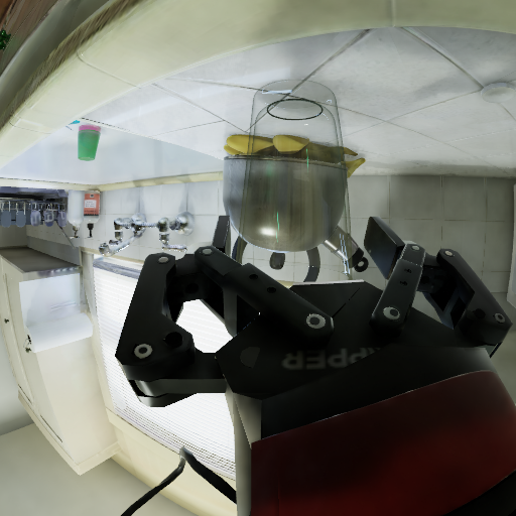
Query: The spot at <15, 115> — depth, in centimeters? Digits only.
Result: 17.5
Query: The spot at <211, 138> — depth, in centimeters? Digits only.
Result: 32.5
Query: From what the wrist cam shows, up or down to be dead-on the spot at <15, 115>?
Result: up
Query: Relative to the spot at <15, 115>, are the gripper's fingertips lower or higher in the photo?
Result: lower
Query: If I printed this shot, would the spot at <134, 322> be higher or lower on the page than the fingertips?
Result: lower
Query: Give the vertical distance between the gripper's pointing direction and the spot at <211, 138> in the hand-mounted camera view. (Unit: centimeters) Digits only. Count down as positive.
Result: -2.5
